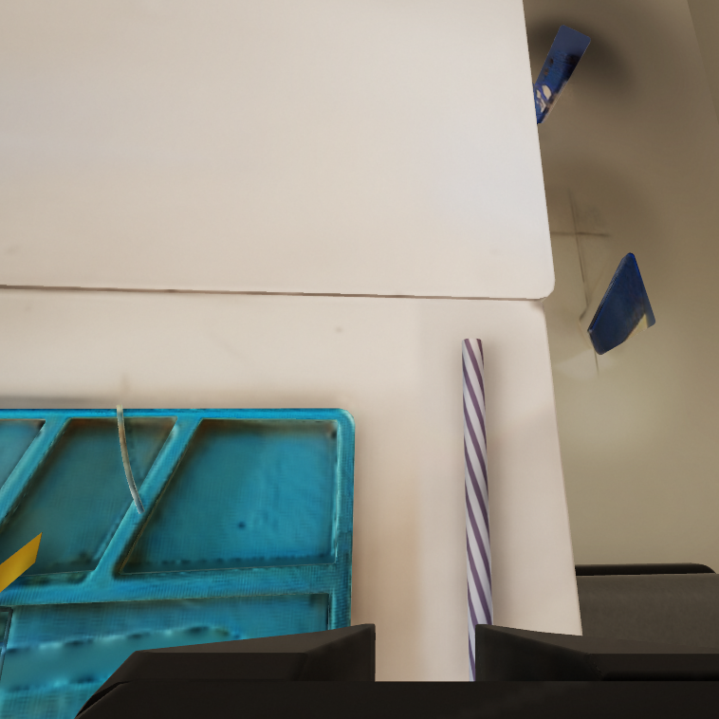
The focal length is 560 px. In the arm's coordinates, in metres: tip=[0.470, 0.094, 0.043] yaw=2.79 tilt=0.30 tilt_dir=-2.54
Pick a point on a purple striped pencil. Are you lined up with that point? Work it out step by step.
Purple striped pencil: at (472, 396)
Where the gripper would land: (390, 618)
Gap right in the image ≈ 0.026 m
Gap up in the image ≈ 0.064 m
Image right, in the arm's axes = (cos(yaw), sin(yaw)) = (cos(2.79), sin(2.79)) = (-0.939, 0.344)
Image up, in the arm's axes = (-sin(yaw), cos(yaw)) = (-0.344, -0.939)
Move = gap right * image right + gap up * image up = 0.026 * (-0.939, 0.344) + 0.064 * (-0.344, -0.939) = (-0.046, -0.051) m
Goal = tip + move = (0.470, 0.094) + (-0.046, -0.051) = (0.424, 0.043) m
Length of the move = sqrt((-0.046)^2 + (-0.051)^2) = 0.069 m
Lined up (within 0.02 m)? 0.069 >= 0.02, so no
